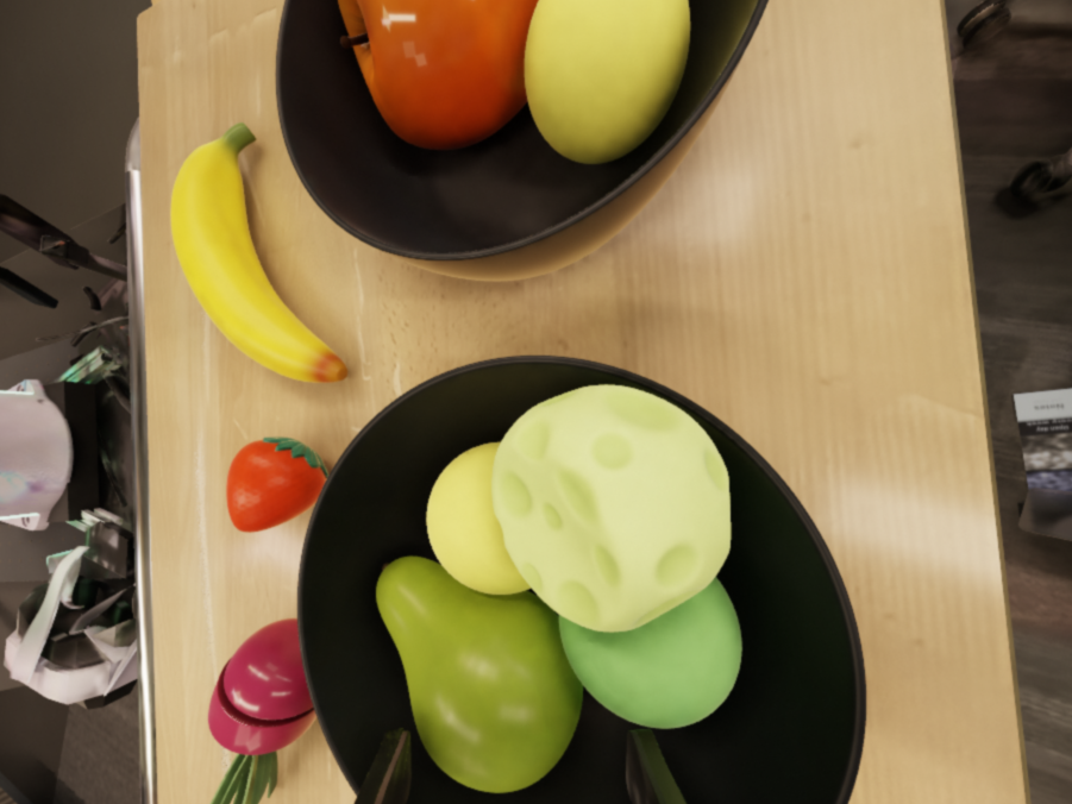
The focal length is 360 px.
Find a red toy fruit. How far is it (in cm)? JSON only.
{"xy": [271, 469], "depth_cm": 17.4}
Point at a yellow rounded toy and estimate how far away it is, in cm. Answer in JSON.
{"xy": [596, 110], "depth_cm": 12.6}
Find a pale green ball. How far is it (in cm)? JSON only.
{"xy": [608, 529], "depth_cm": 7.1}
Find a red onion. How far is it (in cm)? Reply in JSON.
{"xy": [242, 773], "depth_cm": 18.6}
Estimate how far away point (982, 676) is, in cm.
12.7
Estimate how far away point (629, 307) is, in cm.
16.4
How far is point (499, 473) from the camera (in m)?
0.11
